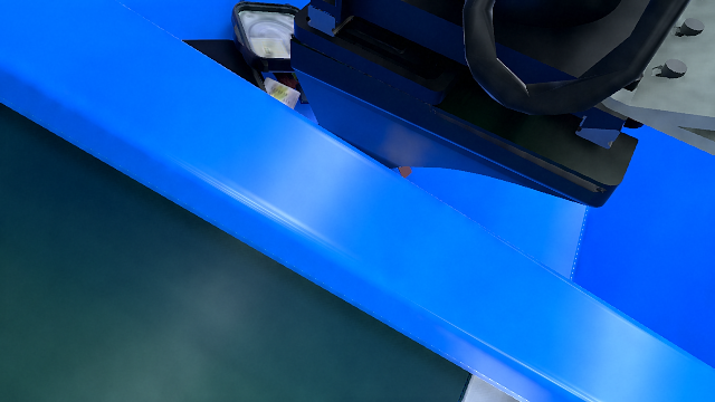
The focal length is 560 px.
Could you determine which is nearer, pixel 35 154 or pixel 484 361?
pixel 484 361

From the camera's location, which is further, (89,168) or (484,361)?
(89,168)

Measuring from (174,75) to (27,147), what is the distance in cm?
14.2

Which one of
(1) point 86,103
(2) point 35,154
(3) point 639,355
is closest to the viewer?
(1) point 86,103

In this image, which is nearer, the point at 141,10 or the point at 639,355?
the point at 639,355

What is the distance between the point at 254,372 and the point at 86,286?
0.232ft

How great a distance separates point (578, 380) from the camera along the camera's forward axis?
11.9 centimetres

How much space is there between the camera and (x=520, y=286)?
124 millimetres

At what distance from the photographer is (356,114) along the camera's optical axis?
0.182 metres

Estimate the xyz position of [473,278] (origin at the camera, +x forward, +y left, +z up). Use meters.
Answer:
(0.120, -0.025, -0.017)

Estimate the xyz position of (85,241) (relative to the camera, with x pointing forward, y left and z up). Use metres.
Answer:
(0.214, 0.104, -0.016)

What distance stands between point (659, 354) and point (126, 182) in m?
0.197

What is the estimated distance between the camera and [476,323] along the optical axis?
0.116 metres

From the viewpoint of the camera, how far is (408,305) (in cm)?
11.4

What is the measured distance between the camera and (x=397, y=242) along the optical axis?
117 mm

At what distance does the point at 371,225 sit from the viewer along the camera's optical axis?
0.116 m

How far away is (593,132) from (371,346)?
139 mm

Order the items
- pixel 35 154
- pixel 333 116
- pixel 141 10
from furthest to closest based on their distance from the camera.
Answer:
pixel 141 10 → pixel 35 154 → pixel 333 116

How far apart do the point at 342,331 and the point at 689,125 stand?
0.156m

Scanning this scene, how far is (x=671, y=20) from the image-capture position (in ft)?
0.287

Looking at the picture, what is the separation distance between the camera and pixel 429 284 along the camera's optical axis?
116 millimetres

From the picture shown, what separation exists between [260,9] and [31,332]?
171 millimetres

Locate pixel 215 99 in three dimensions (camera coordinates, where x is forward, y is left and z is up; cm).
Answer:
(11.4, 2.9, 2.1)
